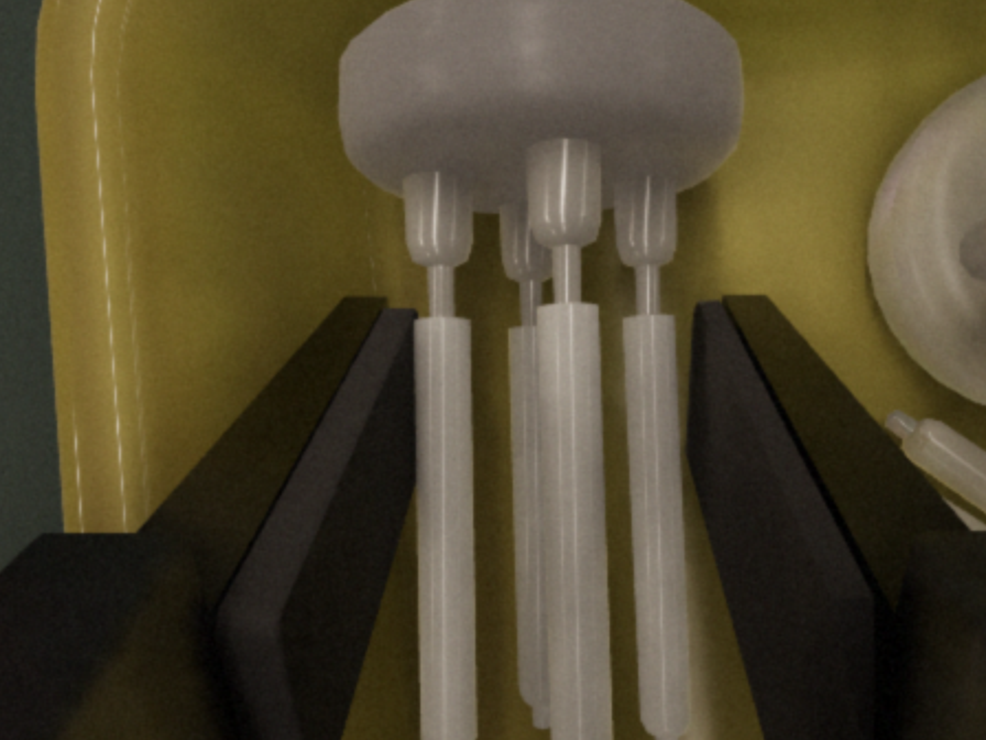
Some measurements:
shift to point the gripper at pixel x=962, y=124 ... 4.0 cm to the right, 2.2 cm up
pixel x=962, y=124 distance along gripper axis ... 1.2 cm
